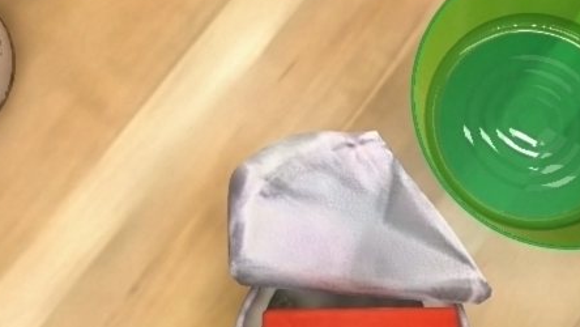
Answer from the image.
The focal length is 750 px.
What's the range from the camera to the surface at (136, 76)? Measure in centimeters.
Its depth is about 34.5 cm.
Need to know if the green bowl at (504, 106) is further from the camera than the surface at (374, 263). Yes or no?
yes
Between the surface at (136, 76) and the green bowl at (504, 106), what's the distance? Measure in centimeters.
Best guess: 16.6 cm.
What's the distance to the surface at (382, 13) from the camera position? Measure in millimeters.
Close to 345 mm.
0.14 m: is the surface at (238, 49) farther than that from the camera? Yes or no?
yes
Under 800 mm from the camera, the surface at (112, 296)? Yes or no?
yes
